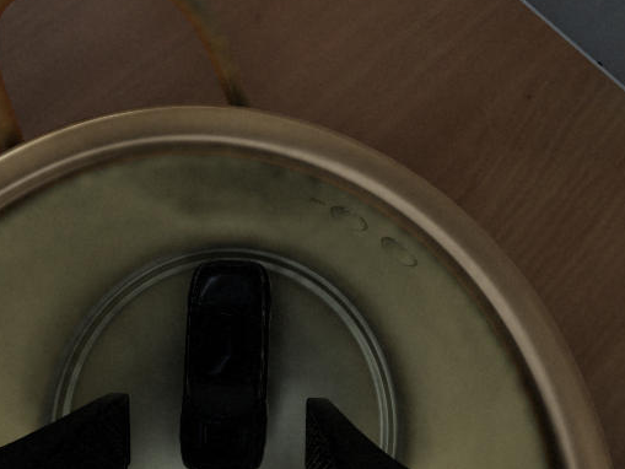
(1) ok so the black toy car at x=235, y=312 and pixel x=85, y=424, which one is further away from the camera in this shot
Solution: black toy car at x=235, y=312
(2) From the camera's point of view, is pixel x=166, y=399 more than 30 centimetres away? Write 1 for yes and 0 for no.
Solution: 0
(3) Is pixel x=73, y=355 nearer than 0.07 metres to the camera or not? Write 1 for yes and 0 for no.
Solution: 0
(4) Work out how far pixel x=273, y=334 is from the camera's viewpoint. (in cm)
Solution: 14.5
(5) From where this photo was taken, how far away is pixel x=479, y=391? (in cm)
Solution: 10.4
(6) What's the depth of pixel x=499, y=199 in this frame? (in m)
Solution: 0.167
